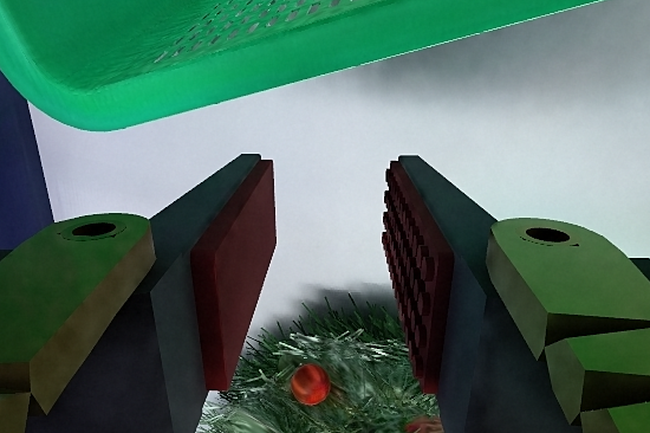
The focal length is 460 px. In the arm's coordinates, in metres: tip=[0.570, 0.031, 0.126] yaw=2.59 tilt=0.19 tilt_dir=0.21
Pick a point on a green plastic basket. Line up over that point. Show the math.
Green plastic basket: pixel (96, 66)
Going straight down, the gripper lands at: (376, 81)
Error right in the image ≈ -0.099 m
Error up in the image ≈ 0.016 m
Image right, in the arm's axes = (cos(yaw), sin(yaw)) = (cos(2.59), sin(2.59)) = (-0.852, 0.524)
Image up, in the arm's axes = (-sin(yaw), cos(yaw)) = (-0.524, -0.852)
Move = error right × image right + error up × image up = -0.099 × (-0.852, 0.524) + 0.016 × (-0.524, -0.852) = (0.076, -0.066) m
Goal = tip + move = (0.570, 0.031) + (0.076, -0.066) = (0.646, -0.035) m
Length of the move = √(0.076² + (-0.066)²) = 0.101 m
Lined up before moving (within 0.02 m)? 0.101 ≥ 0.02, so no
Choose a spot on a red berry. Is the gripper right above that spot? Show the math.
Red berry: pixel (309, 381)
Going straight down, the gripper lands at: (376, 81)
Error right in the image ≈ -0.024 m
Error up in the image ≈ -0.151 m
Image right, in the arm's axes = (cos(yaw), sin(yaw)) = (cos(2.59), sin(2.59)) = (-0.852, 0.524)
Image up, in the arm's axes = (-sin(yaw), cos(yaw)) = (-0.524, -0.852)
Move = error right × image right + error up × image up = -0.024 × (-0.852, 0.524) + (-0.151) × (-0.524, -0.852) = (0.100, 0.116) m
Goal = tip + move = (0.570, 0.031) + (0.100, 0.116) = (0.670, 0.147) m
Length of the move = √(0.100² + 0.116²) = 0.153 m
Lined up (within 0.02 m)? 0.153 ≥ 0.02, so no
